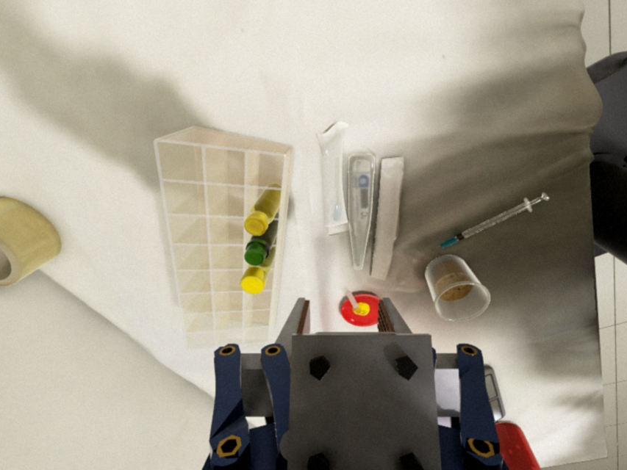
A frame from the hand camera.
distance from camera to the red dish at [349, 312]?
365 millimeters.

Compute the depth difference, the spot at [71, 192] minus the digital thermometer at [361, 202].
42 millimeters.

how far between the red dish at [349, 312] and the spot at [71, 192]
347 millimeters.

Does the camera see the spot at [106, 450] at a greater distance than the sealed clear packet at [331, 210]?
Yes.

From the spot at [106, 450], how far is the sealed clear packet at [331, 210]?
414 millimeters.

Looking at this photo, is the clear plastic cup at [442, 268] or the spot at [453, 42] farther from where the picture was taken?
The clear plastic cup at [442, 268].

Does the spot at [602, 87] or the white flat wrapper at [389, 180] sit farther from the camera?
The spot at [602, 87].

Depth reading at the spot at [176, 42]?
216 millimeters.

